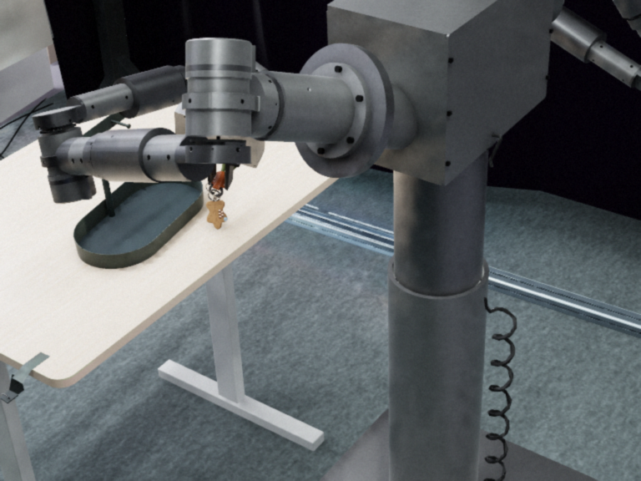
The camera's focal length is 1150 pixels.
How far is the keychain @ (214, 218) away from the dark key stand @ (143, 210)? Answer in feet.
0.5
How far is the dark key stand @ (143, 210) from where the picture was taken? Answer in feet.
7.1
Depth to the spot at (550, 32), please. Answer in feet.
5.3
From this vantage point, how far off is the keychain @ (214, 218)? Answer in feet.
6.8
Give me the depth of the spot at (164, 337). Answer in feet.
10.0
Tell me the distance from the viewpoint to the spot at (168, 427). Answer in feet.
9.0
